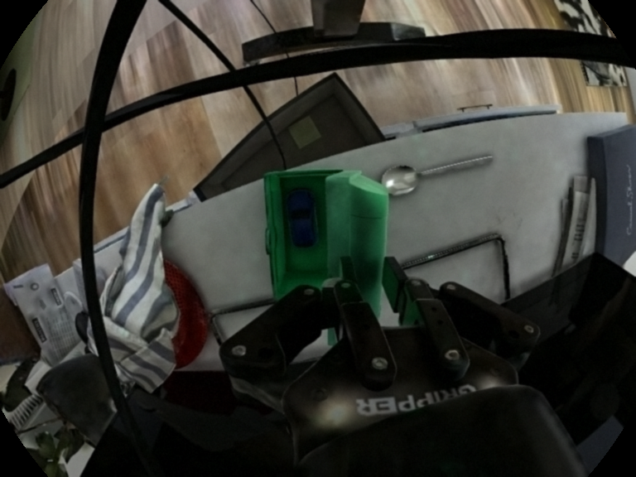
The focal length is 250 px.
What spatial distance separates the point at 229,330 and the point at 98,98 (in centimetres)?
39.5

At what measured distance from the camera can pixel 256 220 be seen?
1.007 feet

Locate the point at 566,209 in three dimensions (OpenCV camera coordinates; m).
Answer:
(0.422, -0.048, 0.267)

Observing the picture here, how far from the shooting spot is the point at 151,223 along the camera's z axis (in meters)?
0.302

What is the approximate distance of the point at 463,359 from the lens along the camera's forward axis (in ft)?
0.208

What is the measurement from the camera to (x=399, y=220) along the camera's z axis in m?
0.298

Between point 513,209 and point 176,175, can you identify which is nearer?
point 513,209

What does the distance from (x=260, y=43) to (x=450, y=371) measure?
87.4cm

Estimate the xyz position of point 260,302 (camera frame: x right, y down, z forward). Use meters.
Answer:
(-0.081, 0.090, 0.335)

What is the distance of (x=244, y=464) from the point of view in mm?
191

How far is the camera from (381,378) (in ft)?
0.202

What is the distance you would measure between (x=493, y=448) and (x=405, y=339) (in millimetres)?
64

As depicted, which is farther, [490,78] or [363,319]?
[490,78]

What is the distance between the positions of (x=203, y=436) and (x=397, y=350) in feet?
1.080

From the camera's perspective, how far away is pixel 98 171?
2.934 ft

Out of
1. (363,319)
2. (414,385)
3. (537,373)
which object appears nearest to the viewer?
(414,385)

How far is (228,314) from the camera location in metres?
0.357
